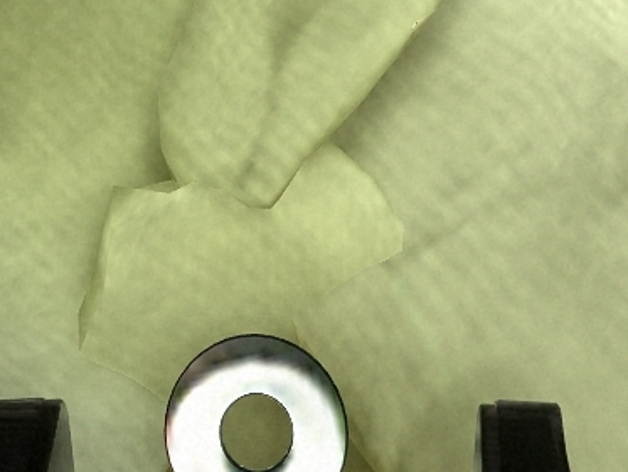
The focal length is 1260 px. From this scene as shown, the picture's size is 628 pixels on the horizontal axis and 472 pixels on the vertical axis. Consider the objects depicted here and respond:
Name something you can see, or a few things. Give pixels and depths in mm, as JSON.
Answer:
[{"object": "washer", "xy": [263, 363], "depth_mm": 140}]

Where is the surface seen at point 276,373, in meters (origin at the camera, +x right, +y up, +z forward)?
(-0.004, -0.015, 0.140)

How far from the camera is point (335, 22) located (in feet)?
0.491

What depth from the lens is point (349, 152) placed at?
15.9 cm

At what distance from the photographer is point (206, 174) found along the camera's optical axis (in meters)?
0.154

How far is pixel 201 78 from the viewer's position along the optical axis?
156mm

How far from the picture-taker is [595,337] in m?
0.144

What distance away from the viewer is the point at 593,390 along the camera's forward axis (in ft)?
0.467

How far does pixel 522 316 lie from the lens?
0.484 feet

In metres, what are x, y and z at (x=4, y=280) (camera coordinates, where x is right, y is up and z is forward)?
(-0.038, -0.005, 0.153)

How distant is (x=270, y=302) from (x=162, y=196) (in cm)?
1.9

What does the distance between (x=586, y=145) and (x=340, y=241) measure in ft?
0.106

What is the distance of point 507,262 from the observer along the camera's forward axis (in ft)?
0.494

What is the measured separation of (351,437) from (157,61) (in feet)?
0.171

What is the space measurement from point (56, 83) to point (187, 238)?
25 millimetres
